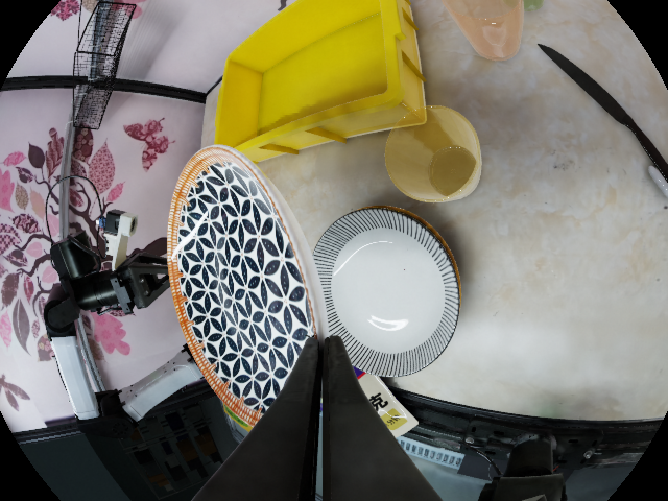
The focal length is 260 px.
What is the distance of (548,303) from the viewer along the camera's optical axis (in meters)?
0.197

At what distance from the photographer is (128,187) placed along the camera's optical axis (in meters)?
0.578

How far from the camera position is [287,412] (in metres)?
0.054

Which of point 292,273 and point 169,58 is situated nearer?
point 292,273

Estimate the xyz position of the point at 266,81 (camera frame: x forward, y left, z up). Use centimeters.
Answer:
(45.0, 14.4, 35.9)

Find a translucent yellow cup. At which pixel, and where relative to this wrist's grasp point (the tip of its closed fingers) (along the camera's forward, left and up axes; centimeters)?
(438, 138), offset (13.7, -11.6, 15.8)

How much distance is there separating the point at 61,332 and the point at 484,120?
0.652 metres

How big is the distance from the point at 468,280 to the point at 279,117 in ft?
1.366

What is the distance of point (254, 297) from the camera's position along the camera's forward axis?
0.177 meters

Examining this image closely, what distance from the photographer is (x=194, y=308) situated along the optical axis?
0.727 ft

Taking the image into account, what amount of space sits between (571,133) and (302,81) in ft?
1.363

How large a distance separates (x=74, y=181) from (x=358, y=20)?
80.3 centimetres

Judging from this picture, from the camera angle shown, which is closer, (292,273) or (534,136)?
(292,273)

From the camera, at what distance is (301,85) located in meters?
0.386

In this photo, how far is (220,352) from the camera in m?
0.209

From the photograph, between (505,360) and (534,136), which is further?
(505,360)

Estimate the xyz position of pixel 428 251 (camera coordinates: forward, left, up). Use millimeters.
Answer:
(259, -100, -1)

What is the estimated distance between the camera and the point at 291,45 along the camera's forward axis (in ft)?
1.191
